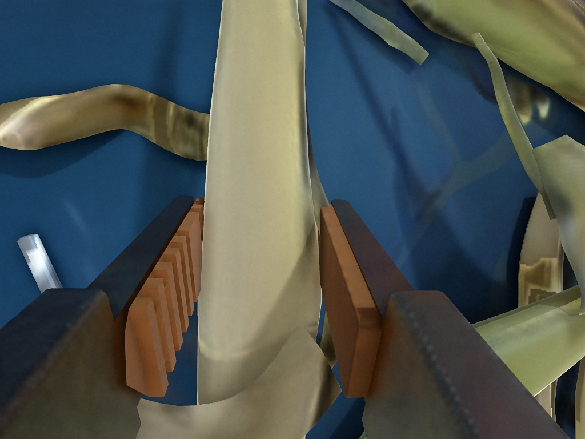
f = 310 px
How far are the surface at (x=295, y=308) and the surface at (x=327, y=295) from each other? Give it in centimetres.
0.9 centimetres

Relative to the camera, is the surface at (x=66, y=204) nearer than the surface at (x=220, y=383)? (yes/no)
No

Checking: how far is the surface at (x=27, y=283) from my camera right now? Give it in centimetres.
12.4 centimetres

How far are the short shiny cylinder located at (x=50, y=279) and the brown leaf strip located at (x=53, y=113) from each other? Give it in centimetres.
6.3 centimetres

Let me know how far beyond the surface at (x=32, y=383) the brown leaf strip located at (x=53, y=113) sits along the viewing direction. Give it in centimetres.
9.1 centimetres

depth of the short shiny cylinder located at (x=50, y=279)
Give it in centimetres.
12.1 centimetres

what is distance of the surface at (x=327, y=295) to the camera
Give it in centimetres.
5.8 centimetres

